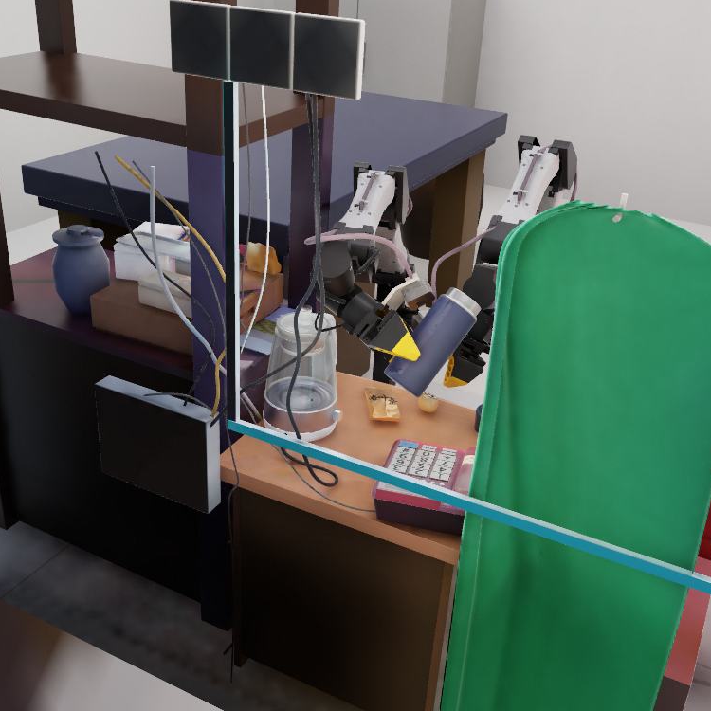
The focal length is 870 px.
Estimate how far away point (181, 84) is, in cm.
148.4
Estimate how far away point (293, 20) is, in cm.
99.6
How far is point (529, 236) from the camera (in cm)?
102.4
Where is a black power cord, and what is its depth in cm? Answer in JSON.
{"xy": [291, 418], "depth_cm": 123.4}
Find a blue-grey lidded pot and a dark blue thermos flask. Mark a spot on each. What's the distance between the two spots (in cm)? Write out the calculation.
Blue-grey lidded pot: pixel (89, 266), depth ≈ 153.8 cm
Dark blue thermos flask: pixel (444, 319), depth ≈ 126.8 cm
Difference in the image plane ≈ 60.2 cm
Depth difference = 153.8 - 126.8 = 27.0 cm
Total distance = √(difference in the image plane² + depth difference²) = √(60.2² + 27.0²) = 66.0 cm
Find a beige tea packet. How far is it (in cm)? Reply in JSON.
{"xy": [377, 405], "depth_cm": 152.4}
